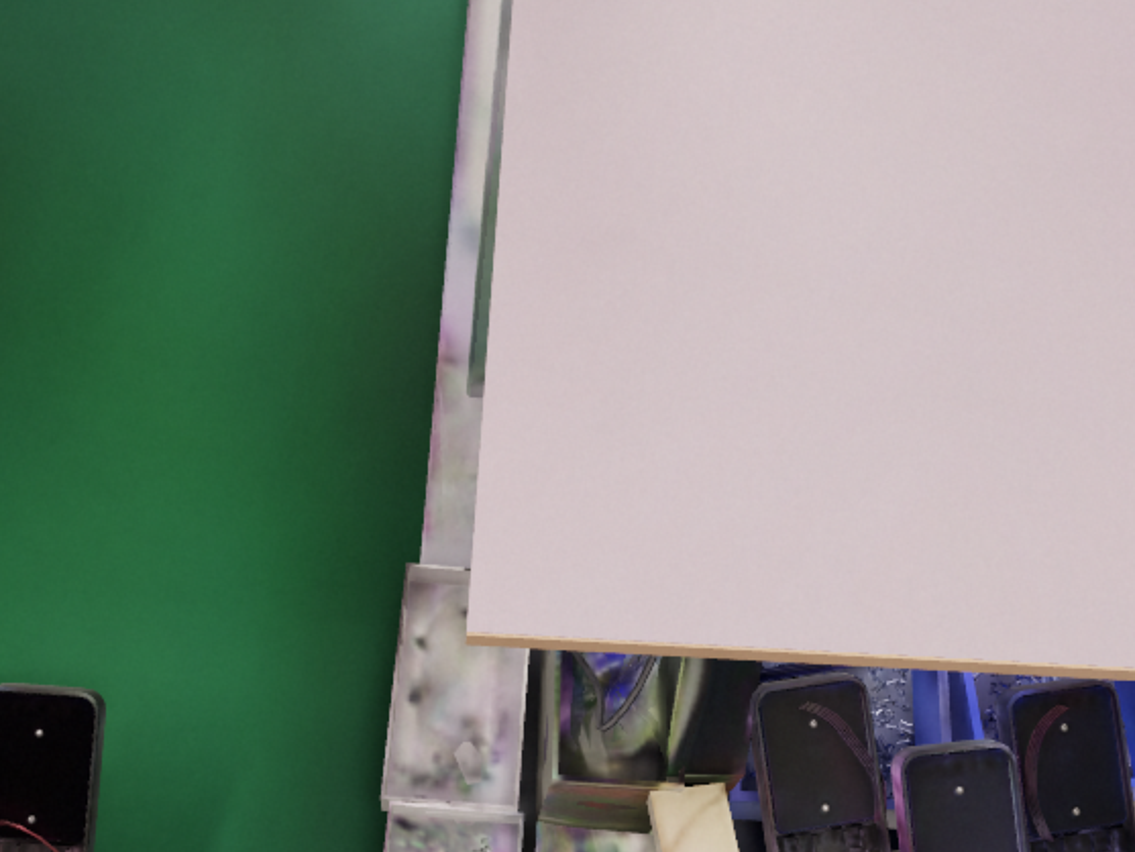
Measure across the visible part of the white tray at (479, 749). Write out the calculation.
Physical size ≈ 13.4 cm
Opposite edges: (449, 806), (466, 568)
Size in the image = √((466 - 449)² + (806 - 568)²) = 239 px
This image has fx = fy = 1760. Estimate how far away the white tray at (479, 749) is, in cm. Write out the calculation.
Depth = focal length · physical size / size in the image = 1760 · 13.4 / 239 = 98.7 cm
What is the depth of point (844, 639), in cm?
55.0
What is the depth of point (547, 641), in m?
0.547
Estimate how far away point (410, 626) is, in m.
1.015
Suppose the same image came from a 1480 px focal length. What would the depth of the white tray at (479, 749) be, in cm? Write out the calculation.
Depth = focal length · physical size / size in the image = 1480 · 13.4 / 239 = 83.0 cm
